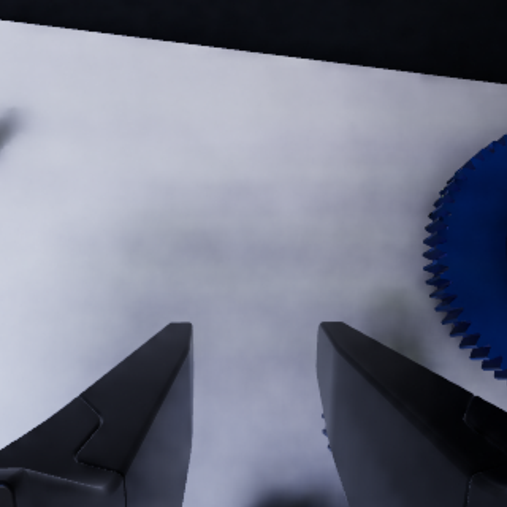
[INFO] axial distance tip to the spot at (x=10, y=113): 5.9 cm.
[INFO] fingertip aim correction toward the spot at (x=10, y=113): 6.0 cm to the left; 3.5 cm up.
